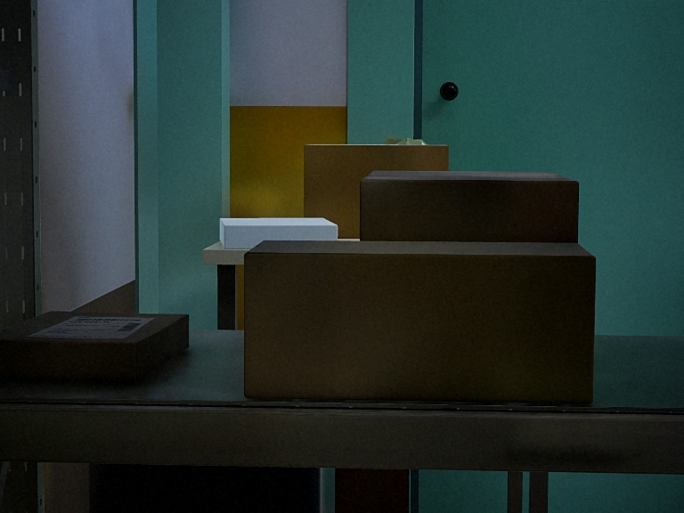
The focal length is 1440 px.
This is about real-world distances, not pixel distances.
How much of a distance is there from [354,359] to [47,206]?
749 millimetres

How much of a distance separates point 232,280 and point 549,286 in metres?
1.412

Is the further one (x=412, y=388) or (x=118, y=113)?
(x=118, y=113)

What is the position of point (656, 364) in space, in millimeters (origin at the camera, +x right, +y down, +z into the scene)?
(273, 94, 1249)

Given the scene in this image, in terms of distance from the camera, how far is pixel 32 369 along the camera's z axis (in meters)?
1.155

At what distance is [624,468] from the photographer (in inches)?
41.09

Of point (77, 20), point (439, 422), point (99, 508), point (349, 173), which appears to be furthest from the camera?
point (349, 173)

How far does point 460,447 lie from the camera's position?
105.0 cm

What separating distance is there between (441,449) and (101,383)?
0.927 ft

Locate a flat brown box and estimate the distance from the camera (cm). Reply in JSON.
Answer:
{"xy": [89, 344], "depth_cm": 114.7}

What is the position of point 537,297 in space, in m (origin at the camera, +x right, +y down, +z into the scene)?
(0.144, 0.030, 1.060)

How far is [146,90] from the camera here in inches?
90.26

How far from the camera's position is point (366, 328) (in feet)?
3.508

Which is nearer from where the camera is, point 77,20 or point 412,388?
point 412,388

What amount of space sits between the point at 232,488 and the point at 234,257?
56.2 centimetres

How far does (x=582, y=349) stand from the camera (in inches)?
41.78

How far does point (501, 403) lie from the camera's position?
1.068 m

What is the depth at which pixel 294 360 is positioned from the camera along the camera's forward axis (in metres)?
1.075
